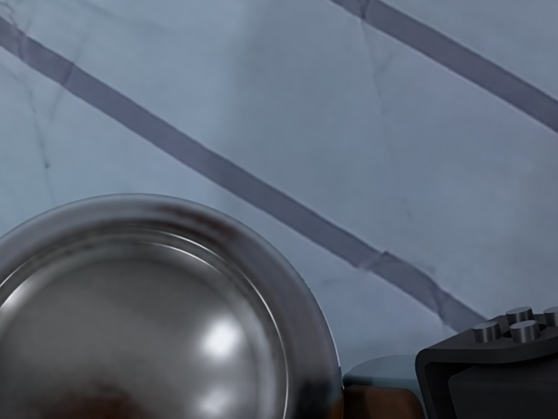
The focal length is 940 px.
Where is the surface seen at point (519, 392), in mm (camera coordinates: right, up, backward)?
(32, -24, -125)

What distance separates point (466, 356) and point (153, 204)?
55 millimetres

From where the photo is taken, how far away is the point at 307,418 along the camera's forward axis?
13.8 centimetres

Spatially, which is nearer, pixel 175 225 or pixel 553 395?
pixel 553 395

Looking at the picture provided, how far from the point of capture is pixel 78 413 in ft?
0.465

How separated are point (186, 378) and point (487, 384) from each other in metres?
0.045

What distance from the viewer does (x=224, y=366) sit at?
0.472ft

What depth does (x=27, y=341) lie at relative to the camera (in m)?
0.143

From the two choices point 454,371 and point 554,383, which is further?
point 454,371

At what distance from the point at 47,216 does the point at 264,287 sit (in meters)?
0.038

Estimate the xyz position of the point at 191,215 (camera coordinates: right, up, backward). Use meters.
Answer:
(-0.014, -0.001, -0.151)

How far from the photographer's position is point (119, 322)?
147 millimetres

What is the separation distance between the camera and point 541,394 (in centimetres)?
12.2

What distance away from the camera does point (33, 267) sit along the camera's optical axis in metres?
0.144

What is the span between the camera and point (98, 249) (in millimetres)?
147

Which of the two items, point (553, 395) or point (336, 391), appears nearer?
point (553, 395)

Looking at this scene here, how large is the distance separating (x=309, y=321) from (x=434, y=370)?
20 mm

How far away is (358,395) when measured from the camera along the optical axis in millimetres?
151

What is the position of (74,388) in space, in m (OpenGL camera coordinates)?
(-0.031, -0.027, -0.143)

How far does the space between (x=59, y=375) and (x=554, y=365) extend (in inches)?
2.85

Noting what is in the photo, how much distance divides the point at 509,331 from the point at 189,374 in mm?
48
